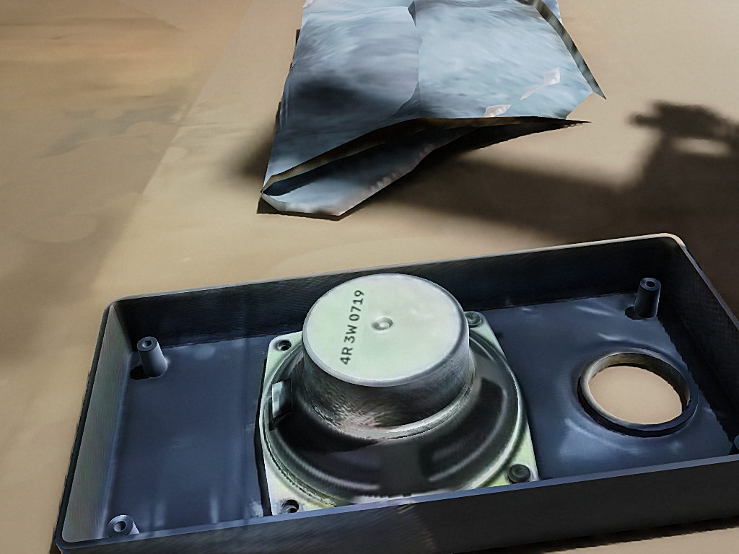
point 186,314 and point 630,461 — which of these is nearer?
point 630,461

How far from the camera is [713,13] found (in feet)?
1.28

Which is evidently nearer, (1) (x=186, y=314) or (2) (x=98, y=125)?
(1) (x=186, y=314)

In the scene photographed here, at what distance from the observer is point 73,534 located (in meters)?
0.17

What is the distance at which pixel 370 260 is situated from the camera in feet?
0.85

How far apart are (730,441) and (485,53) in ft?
0.67

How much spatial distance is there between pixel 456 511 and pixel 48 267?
171 millimetres

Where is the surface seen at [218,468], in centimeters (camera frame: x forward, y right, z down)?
(19.6, -3.7, 4.7)

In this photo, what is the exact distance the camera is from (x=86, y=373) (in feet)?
0.75

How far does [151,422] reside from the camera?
209 mm

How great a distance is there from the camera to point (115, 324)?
0.22 meters

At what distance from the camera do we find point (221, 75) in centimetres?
37.5

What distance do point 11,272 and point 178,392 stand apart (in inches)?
3.62

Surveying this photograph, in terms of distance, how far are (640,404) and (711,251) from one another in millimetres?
72

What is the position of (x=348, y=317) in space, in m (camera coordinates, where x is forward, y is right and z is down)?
(0.185, -0.005, 0.009)

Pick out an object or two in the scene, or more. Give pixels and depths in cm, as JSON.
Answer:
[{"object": "grey cloth", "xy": [416, 62], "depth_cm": 33.5}]

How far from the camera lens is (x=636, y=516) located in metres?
0.17

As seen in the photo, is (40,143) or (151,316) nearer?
(151,316)
